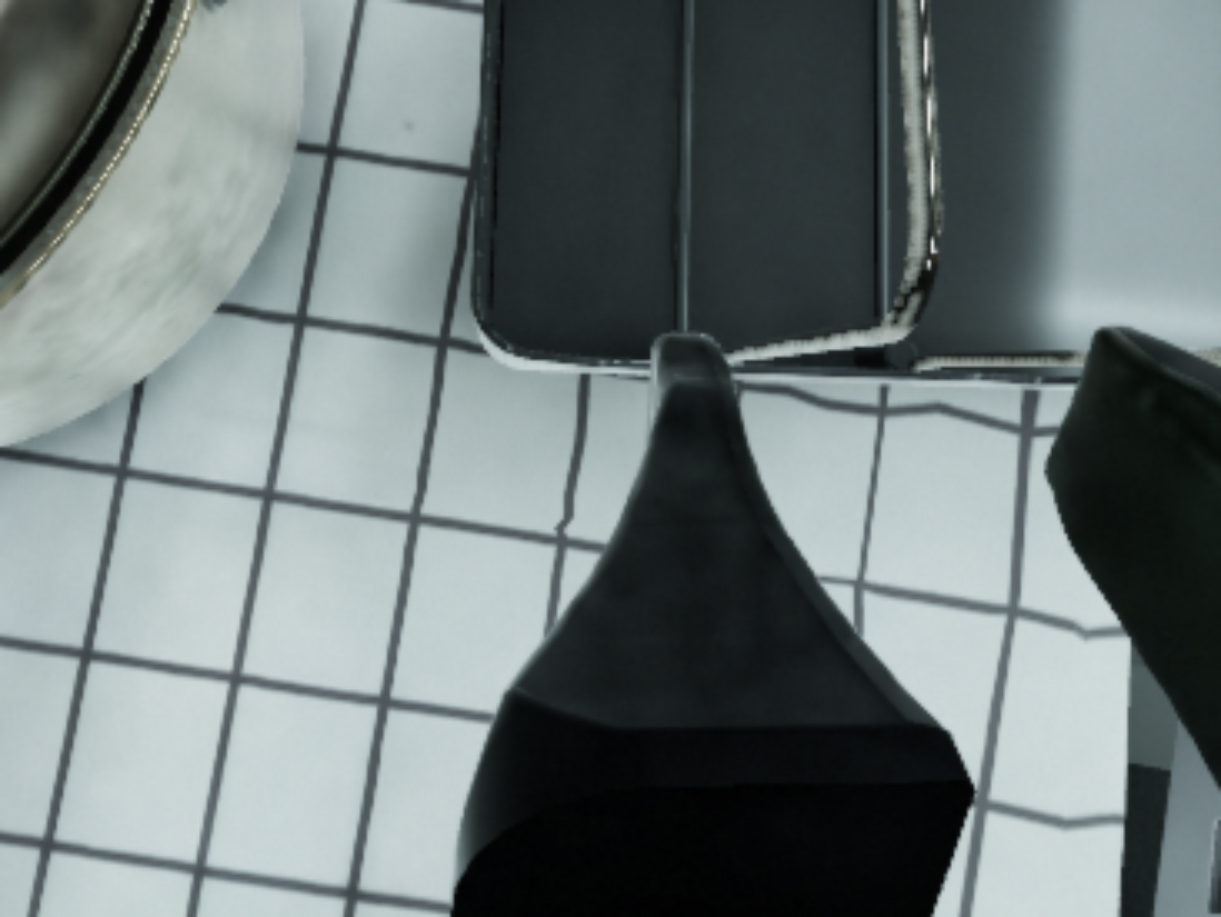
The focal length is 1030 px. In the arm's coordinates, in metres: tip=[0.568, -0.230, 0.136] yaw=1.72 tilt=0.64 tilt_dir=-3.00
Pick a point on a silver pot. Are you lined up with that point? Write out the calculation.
Silver pot: pixel (201, 95)
Going straight down, the gripper lands at: (665, 421)
Gap right in the picture ≈ -0.102 m
Gap up in the picture ≈ 0.062 m
Picture right, in the arm's axes = (cos(yaw), sin(yaw)) = (cos(1.72), sin(1.72)) = (-0.149, 0.989)
Picture up, in the arm's axes = (-sin(yaw), cos(yaw)) = (-0.989, -0.149)
Move = gap right × picture right + gap up × picture up = -0.102 × (-0.149, 0.989) + 0.062 × (-0.989, -0.149) = (-0.046, -0.110) m
Goal = tip + move = (0.568, -0.230) + (-0.046, -0.110) = (0.522, -0.340) m
Length of the move = √((-0.046)² + (-0.110)²) = 0.119 m
Lined up (within 0.02 m)? 0.119 ≥ 0.02, so no
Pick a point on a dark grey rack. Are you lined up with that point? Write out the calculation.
Dark grey rack: pixel (872, 21)
Going straight down, the gripper lands at: (665, 421)
Gap right in the picture ≈ 0.046 m
Gap up in the picture ≈ 0.096 m
Picture right, in the arm's axes = (cos(yaw), sin(yaw)) = (cos(1.72), sin(1.72)) = (-0.149, 0.989)
Picture up, in the arm's axes = (-sin(yaw), cos(yaw)) = (-0.989, -0.149)
Move = gap right × picture right + gap up × picture up = 0.046 × (-0.149, 0.989) + 0.096 × (-0.989, -0.149) = (-0.102, 0.031) m
Goal = tip + move = (0.568, -0.230) + (-0.102, 0.031) = (0.466, -0.199) m
Length of the move = √((-0.102)² + 0.031²) = 0.107 m
Lined up (within 0.02 m)? 0.107 ≥ 0.02, so no
